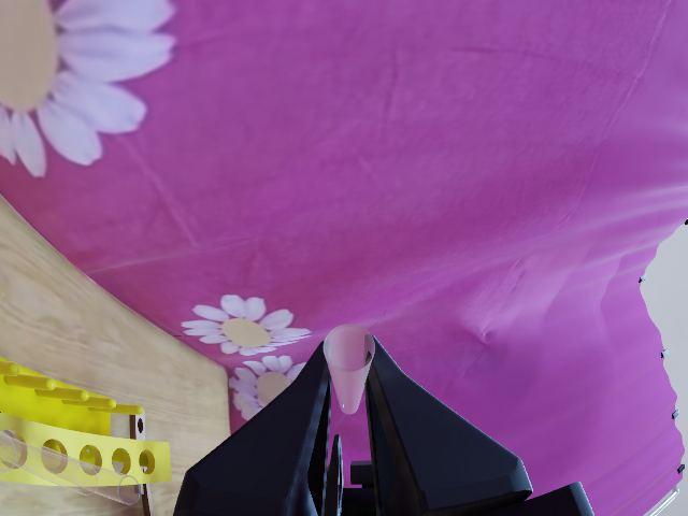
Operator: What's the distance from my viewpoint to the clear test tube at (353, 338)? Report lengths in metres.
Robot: The camera is 0.092 metres from the clear test tube at (353, 338).
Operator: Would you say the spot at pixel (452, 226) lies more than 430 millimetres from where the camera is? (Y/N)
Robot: N.
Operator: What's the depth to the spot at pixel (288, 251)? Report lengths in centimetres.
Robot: Around 27.7 centimetres.
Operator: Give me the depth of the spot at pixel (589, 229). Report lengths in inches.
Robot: Approximately 13.2 inches.
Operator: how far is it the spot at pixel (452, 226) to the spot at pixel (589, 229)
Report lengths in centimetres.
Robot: Just about 25.6 centimetres.
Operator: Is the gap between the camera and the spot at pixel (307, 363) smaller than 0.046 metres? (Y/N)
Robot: N.
